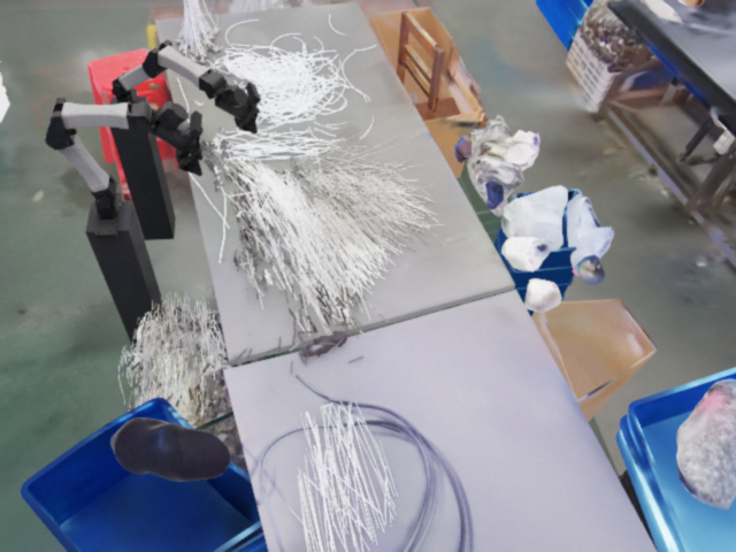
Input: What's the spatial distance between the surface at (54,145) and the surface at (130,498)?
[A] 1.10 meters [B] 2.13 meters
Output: A
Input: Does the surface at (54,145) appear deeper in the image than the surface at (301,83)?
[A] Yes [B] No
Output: B
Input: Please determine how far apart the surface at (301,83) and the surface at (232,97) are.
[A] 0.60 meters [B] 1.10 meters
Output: A
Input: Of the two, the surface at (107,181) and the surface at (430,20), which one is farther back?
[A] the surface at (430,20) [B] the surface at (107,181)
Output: A
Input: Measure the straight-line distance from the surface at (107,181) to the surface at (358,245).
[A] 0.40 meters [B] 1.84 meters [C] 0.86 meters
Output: C
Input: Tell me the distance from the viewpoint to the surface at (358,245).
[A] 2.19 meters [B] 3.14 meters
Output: A
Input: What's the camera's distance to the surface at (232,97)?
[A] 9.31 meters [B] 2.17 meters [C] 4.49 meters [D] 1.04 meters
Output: B
